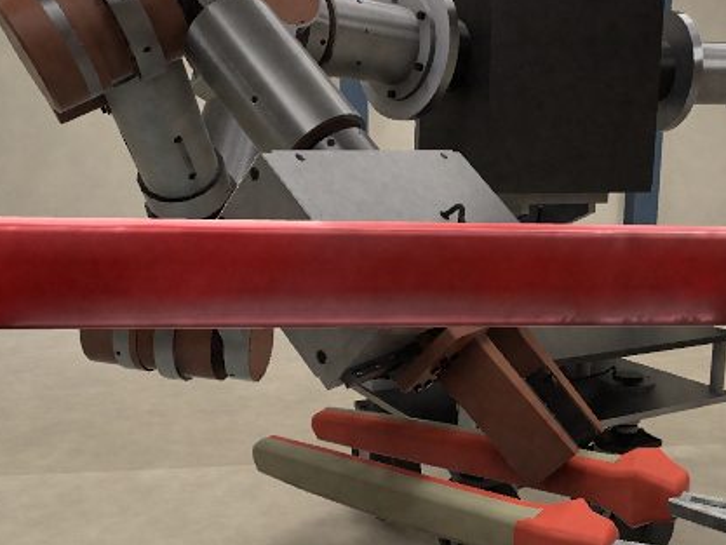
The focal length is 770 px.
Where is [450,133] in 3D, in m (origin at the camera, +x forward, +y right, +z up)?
(1.029, 0.117, 0.185)

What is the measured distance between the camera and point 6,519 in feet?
4.504

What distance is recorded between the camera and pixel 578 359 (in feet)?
3.048

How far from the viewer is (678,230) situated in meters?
0.196

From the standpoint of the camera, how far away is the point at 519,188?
0.979 metres

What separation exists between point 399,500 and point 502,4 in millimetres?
776

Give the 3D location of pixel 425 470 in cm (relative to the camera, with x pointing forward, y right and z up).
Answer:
(154.2, 12.8, -40.3)

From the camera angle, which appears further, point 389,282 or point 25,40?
point 25,40

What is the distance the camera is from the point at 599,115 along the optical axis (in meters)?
1.018

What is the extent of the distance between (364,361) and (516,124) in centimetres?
73.4

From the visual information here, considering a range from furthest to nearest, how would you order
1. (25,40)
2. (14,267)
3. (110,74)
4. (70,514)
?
(70,514) > (110,74) > (25,40) > (14,267)

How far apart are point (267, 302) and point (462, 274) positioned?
0.048 metres

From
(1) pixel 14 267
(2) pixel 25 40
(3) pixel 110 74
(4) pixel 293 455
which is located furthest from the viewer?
(3) pixel 110 74

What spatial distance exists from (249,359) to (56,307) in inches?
16.89

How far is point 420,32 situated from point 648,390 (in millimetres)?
593

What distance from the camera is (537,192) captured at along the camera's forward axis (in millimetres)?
991

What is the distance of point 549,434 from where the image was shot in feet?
0.968

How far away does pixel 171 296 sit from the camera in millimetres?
189

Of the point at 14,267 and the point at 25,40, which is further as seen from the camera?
the point at 25,40

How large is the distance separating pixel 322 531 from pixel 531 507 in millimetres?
1093

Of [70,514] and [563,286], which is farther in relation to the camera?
[70,514]

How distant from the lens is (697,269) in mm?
193

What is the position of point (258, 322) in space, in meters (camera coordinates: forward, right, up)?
(0.191, -0.025, -0.012)
